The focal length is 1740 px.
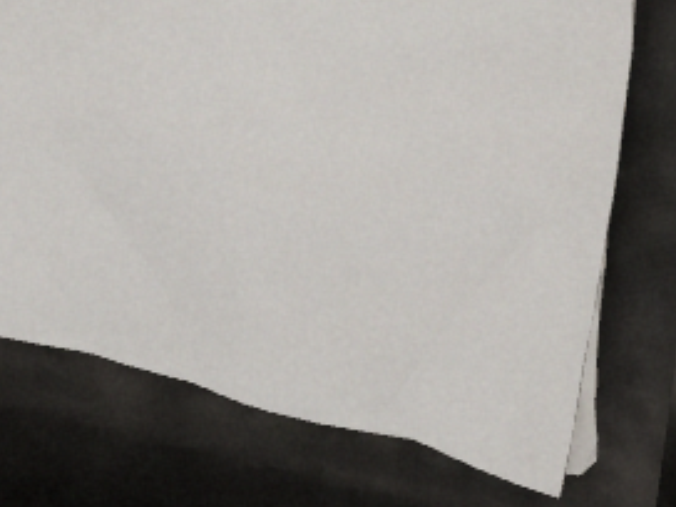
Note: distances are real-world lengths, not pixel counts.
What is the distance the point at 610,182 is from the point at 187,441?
67mm

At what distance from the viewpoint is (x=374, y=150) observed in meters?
0.162

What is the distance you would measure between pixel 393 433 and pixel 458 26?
5.0 centimetres

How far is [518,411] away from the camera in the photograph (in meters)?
0.172

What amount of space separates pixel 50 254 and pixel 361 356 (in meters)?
0.036

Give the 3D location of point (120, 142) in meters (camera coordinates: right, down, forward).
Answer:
(-0.022, -0.011, 0.175)

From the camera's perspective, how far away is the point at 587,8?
0.147m

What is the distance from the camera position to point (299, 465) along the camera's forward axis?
195mm

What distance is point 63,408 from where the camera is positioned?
20.4 centimetres

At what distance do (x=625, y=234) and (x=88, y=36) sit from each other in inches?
2.17

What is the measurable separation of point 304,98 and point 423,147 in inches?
0.48

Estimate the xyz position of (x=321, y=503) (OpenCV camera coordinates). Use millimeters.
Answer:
(-2, 28, 197)

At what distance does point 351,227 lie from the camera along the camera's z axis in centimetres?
16.8

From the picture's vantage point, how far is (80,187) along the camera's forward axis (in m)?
0.181

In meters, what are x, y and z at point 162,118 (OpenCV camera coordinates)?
(-0.017, -0.013, 0.170)

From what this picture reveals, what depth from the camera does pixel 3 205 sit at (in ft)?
0.612

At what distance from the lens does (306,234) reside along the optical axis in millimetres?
171
